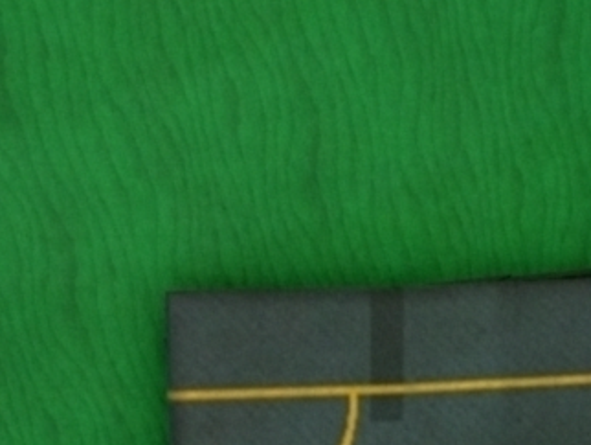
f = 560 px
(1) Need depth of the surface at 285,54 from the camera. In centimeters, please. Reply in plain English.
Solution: Along the camera's viewing axis, the surface at 285,54 is 17.0 cm out.
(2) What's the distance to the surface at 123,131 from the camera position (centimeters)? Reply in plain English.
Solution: From where the picture was taken, the surface at 123,131 is about 16.2 cm away.
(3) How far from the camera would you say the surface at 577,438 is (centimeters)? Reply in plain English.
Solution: The depth of the surface at 577,438 is 17.5 cm.
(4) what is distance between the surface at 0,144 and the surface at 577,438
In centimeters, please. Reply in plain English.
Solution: The Euclidean distance from the surface at 0,144 to the surface at 577,438 measures 19.3 cm.
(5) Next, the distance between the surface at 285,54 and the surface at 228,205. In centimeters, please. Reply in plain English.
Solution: The distance of the surface at 285,54 from the surface at 228,205 is about 4.6 cm.
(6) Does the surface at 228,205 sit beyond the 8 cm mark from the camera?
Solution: yes
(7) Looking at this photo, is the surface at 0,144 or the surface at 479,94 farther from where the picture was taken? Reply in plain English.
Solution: When the surface at 0,144 and the surface at 479,94 are compared by camera distance, the farther is the surface at 479,94.
